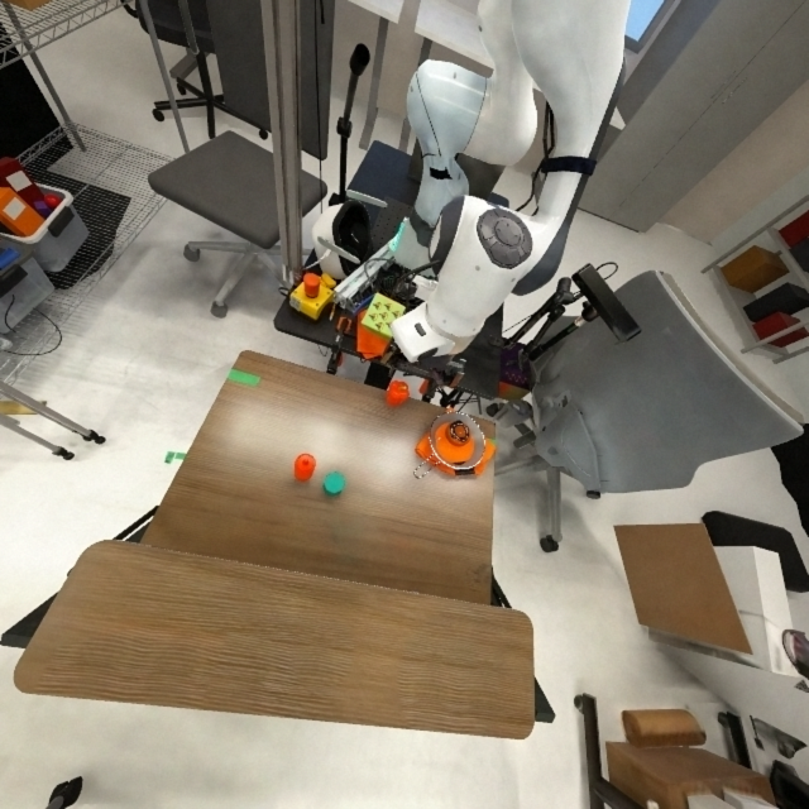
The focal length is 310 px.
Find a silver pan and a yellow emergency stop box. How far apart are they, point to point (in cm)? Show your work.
Silver pan: at (475, 431), depth ≈ 72.8 cm
Yellow emergency stop box: at (310, 305), depth ≈ 71.5 cm
Gap across the image ≈ 48.6 cm
Depth gap = 72.8 - 71.5 = 1.3 cm
Straight-line distance = √(gap across the image² + depth gap²) = √(48.6² + 1.3²) = 48.6 cm
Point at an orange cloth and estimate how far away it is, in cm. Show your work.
Pixel: (462, 456)
Edges: (435, 435), (471, 455)
Apparent size = √((471 - 435)² + (455 - 435)²) = 41 px
True size ≈ 9.5 cm
Distance = focal length · true size / apparent size = 310 · 9.5 / 41 = 71.8 cm
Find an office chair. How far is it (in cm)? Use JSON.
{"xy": [235, 181], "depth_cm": 118.7}
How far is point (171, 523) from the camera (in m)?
0.517
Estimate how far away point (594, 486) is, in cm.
101.3
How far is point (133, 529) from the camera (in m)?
0.471
